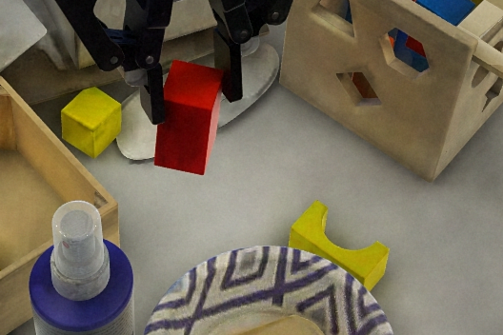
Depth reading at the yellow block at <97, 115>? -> ~74.3 cm
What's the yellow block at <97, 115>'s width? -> ~4.4 cm
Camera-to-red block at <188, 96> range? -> ~57.1 cm
